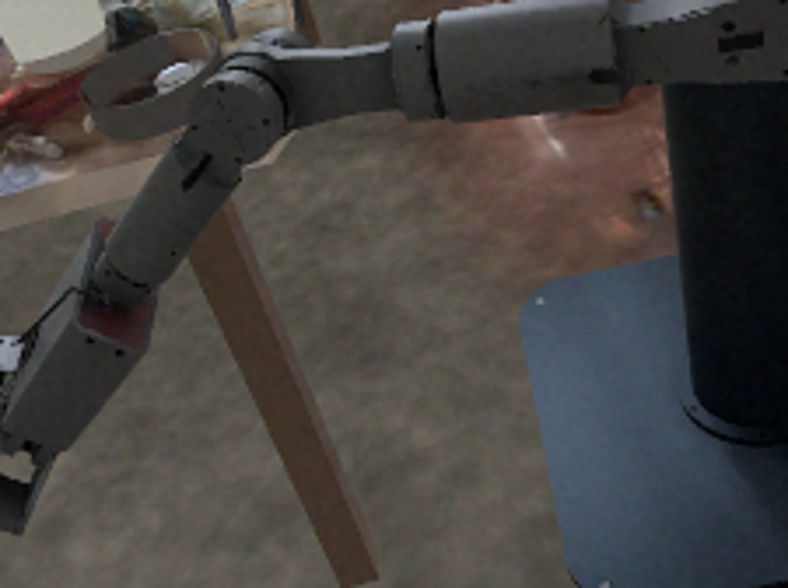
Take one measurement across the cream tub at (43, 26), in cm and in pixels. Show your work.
Physical span ≈ 9.8 cm
Opposite edges: (3, 38), (97, 2)
Span in the image = √((97 - 3)² + (38 - 2)²) = 101 px
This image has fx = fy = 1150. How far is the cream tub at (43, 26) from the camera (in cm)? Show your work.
Depth = focal length × physical span / span in the image = 1150 × 9.8 / 101 = 111.6 cm
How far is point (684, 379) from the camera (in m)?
1.389
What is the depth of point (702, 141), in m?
1.076
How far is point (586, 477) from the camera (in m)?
1.325
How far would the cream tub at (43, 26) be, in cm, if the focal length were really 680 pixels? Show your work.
Depth = focal length × physical span / span in the image = 680 × 9.8 / 101 = 66.0 cm
